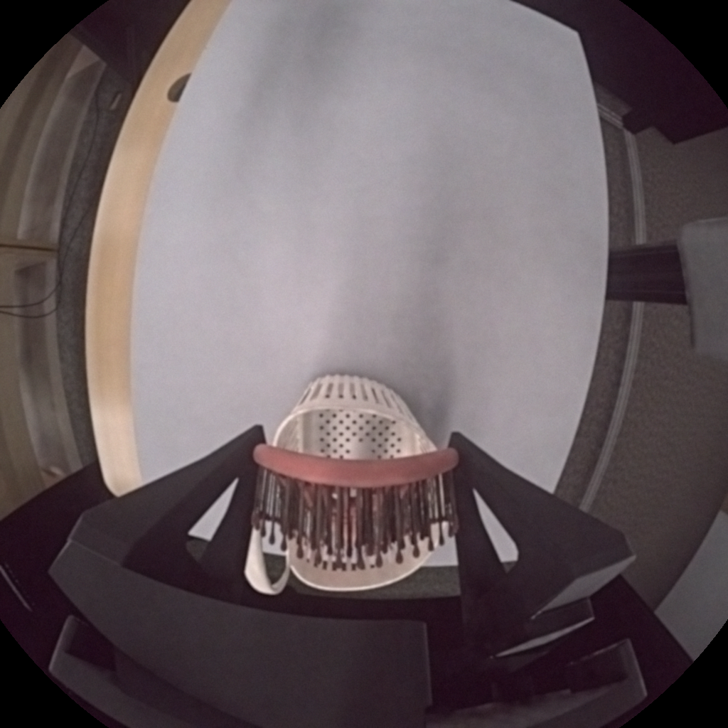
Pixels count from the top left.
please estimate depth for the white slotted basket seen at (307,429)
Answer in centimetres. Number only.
27.2
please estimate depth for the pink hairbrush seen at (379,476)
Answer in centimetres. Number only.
7.0
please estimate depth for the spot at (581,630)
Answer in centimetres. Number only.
77.0
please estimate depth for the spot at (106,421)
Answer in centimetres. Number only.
29.1
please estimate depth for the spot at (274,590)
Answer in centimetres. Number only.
13.8
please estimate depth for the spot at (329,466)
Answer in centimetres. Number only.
7.1
